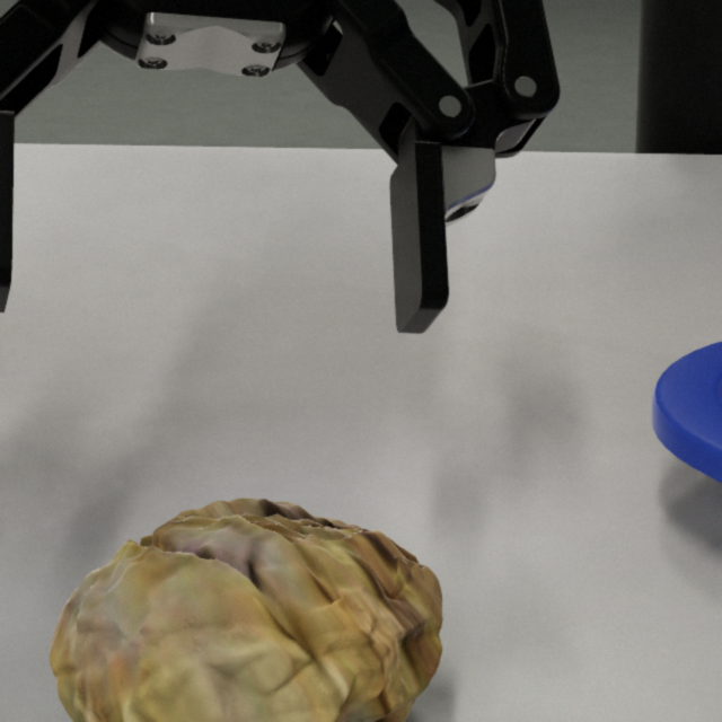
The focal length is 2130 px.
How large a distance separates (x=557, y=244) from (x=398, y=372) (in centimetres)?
12.9

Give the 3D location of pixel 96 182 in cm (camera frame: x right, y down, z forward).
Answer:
(-10.1, -6.8, 81.3)

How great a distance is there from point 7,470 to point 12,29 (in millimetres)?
155

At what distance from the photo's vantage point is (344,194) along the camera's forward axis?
78.7 centimetres

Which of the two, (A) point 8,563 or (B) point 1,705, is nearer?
(B) point 1,705

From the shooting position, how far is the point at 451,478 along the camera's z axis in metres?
0.546

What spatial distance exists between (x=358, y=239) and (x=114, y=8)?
0.948ft

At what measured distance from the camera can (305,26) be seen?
1.517ft

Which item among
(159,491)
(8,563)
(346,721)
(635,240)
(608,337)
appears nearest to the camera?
(346,721)

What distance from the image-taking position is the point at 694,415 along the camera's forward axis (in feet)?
1.625

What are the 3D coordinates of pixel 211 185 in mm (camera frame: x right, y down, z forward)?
(-56, -66, 804)

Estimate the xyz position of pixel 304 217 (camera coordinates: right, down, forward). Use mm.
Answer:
(-20, -51, 762)

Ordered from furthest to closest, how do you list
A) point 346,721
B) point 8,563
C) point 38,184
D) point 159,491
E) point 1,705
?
point 38,184, point 159,491, point 8,563, point 1,705, point 346,721

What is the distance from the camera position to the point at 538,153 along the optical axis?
32.71 inches

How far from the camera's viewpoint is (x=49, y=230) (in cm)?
75.7

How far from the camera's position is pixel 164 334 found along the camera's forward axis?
653 millimetres

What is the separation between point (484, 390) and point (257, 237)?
0.165m

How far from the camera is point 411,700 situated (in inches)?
16.02

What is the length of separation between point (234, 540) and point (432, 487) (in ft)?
0.482

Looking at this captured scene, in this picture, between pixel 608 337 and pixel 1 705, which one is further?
pixel 608 337

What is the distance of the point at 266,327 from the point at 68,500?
5.18 inches

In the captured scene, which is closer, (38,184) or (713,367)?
(713,367)

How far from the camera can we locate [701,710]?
0.436 meters
